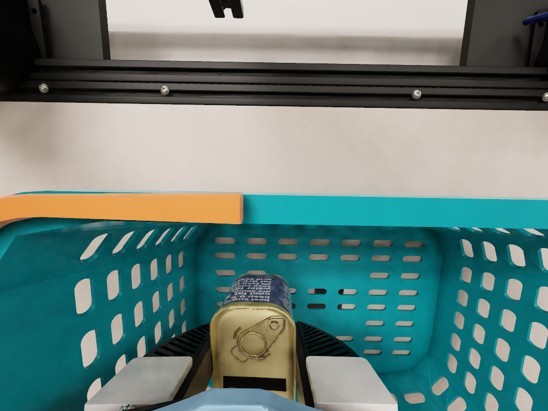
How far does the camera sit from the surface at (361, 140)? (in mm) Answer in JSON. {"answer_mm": 228}
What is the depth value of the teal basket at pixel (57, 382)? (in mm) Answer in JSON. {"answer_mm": 111}
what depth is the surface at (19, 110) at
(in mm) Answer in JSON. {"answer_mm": 221}
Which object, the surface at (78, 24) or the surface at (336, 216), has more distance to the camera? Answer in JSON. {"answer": "surface at (78, 24)"}
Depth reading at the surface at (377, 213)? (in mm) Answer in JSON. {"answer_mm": 77}
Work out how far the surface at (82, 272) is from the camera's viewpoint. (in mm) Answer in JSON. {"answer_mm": 119}
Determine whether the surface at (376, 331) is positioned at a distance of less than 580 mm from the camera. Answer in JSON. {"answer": true}
